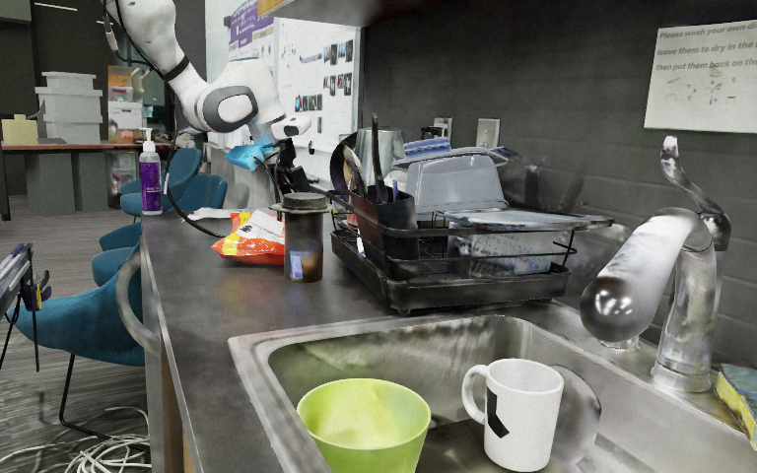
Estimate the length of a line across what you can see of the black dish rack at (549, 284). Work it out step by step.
Actual span ~ 40.7 cm
Opposite edges: (331, 244), (567, 282)
Apparent span = sqrt((567 - 331)**2 + (282 - 244)**2) = 239 px
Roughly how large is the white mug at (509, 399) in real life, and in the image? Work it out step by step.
Actual span ~ 12.7 cm
Opposite edges: (497, 463), (518, 358)
Apparent span = sqrt((518 - 497)**2 + (463 - 358)**2) = 107 px
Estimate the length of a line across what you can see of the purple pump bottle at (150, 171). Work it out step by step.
Actual span ~ 21.2 cm
Opposite edges: (148, 128), (152, 214)
Apparent span = sqrt((152 - 148)**2 + (214 - 128)**2) = 86 px
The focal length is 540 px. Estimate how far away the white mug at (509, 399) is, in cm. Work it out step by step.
Distance from the camera = focal length * actual span / apparent span = 540 * 12.7 / 107 = 64.1 cm
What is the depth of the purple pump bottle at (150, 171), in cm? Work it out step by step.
Distance from the camera = focal length * actual span / apparent span = 540 * 21.2 / 86 = 133.1 cm
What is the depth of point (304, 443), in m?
0.444
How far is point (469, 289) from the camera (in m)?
0.743
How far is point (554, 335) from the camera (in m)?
0.696
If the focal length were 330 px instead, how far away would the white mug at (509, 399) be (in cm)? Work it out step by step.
Distance from the camera = focal length * actual span / apparent span = 330 * 12.7 / 107 = 39.2 cm
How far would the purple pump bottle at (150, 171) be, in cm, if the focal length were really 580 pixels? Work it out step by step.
Distance from the camera = focal length * actual span / apparent span = 580 * 21.2 / 86 = 143.0 cm
